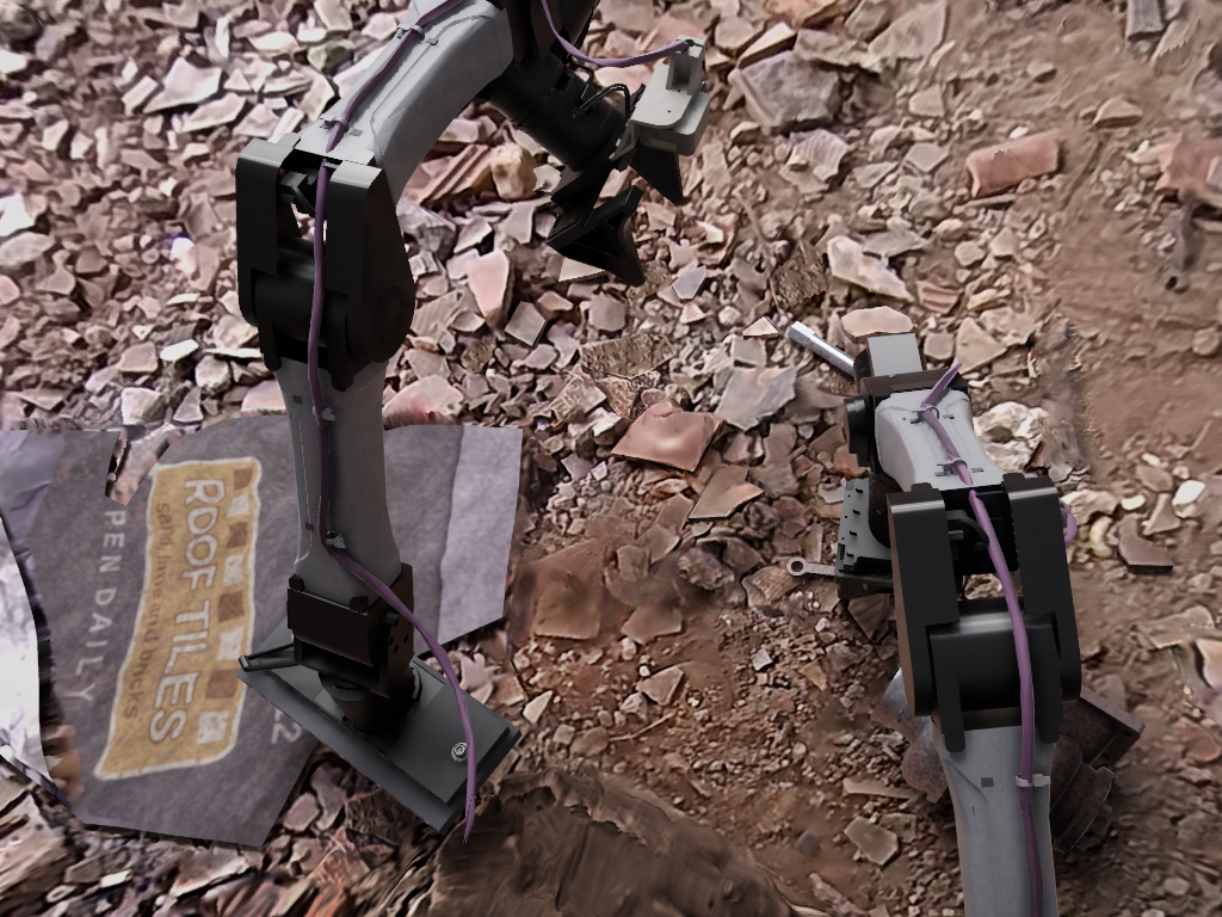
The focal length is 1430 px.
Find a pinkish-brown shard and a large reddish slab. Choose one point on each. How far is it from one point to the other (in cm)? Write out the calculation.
Pinkish-brown shard: at (1143, 551), depth ≈ 121.2 cm
Large reddish slab: at (677, 448), depth ≈ 131.6 cm
Offset in the image plane ≈ 39.9 cm
Depth offset = 131.6 - 121.2 = 10.4 cm
Total distance = √(offset in the image plane² + depth offset²) = √(39.9² + 10.4²) = 41.2 cm
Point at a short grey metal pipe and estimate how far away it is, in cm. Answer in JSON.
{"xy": [827, 348], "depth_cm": 135.6}
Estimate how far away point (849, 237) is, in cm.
144.3
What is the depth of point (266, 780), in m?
1.202
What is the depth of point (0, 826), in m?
1.223
